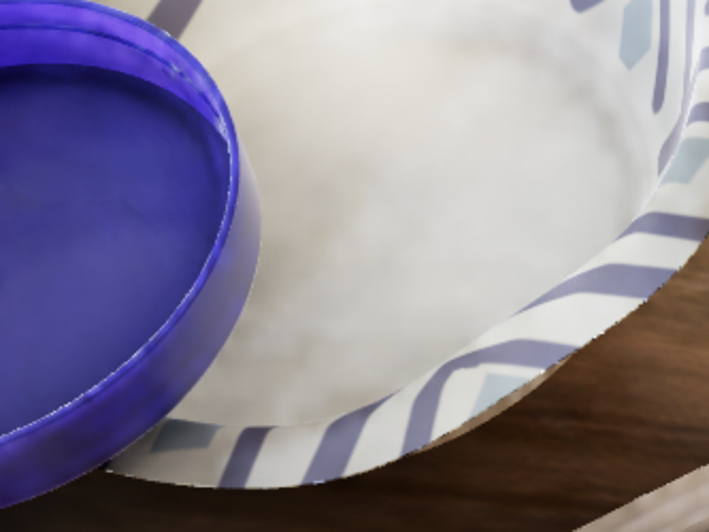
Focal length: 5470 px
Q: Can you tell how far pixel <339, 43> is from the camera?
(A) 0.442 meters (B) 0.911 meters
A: (B)
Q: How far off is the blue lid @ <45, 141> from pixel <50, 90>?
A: 0.011 meters.
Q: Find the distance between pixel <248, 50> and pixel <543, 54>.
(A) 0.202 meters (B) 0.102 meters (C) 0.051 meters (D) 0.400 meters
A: (C)
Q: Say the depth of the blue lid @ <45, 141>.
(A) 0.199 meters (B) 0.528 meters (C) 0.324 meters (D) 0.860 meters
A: (D)
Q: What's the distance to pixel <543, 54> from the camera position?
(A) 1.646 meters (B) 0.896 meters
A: (B)
